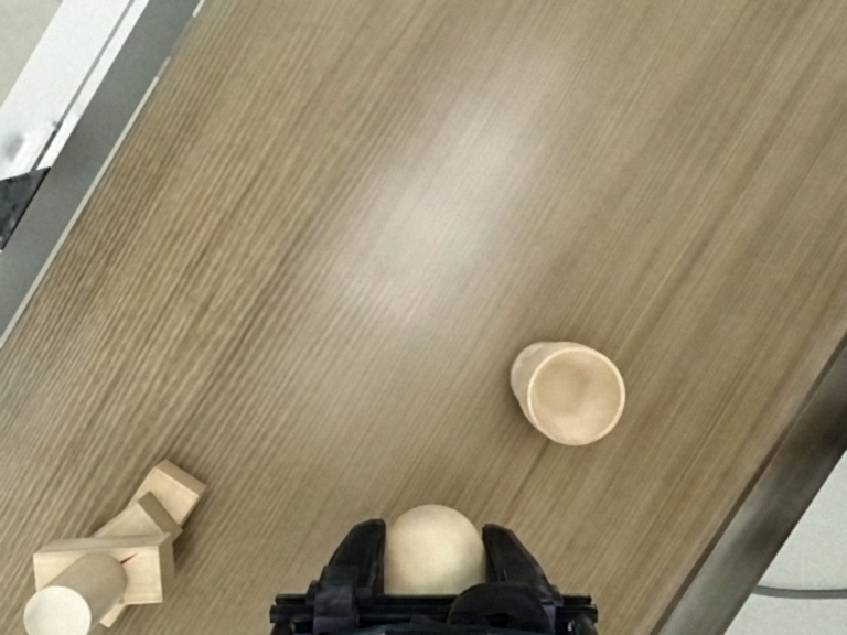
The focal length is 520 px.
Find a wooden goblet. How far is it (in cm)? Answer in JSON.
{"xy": [551, 383], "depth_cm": 27.0}
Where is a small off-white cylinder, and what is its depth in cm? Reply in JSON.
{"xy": [55, 615], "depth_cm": 22.6}
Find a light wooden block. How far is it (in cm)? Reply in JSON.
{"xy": [147, 568], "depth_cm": 25.7}
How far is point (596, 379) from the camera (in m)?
0.26
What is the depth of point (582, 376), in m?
0.27
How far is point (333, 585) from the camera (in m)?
0.15
